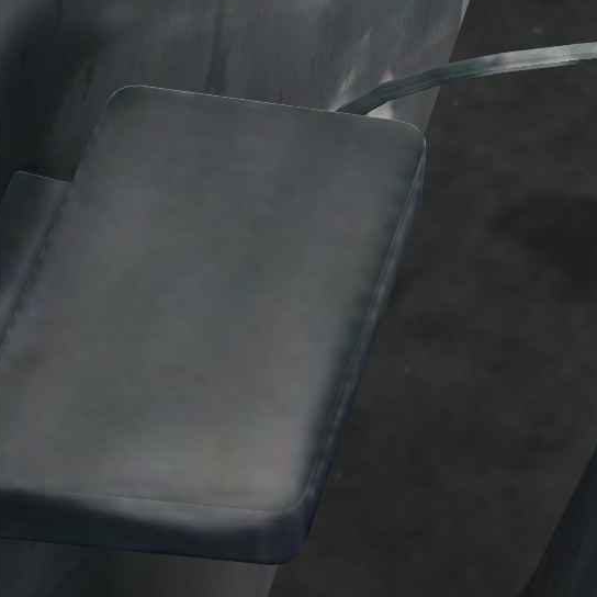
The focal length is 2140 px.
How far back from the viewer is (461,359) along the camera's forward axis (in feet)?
4.536

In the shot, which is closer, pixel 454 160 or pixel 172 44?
pixel 172 44

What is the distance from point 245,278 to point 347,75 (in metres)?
0.588

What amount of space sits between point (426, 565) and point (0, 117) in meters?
0.770

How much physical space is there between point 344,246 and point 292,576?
2.529ft

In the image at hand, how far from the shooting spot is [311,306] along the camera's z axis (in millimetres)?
530

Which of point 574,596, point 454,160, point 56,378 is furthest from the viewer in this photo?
point 454,160

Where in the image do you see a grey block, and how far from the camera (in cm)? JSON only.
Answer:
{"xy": [100, 393], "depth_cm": 51.5}

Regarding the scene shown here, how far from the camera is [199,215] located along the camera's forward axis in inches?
21.50

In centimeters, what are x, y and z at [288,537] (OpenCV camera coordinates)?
(-0.2, 5.7, 50.9)

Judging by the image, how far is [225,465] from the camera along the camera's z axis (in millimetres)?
503

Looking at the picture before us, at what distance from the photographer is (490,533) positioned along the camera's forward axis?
1.308m

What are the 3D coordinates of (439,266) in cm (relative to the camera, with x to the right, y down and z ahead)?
(9.4, -2.2, 142.6)

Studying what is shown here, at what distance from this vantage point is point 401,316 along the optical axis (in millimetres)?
1402

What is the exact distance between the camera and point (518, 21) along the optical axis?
1.554 meters

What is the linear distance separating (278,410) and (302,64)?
48.7 cm

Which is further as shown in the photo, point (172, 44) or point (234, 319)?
point (172, 44)

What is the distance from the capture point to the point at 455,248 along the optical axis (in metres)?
1.434
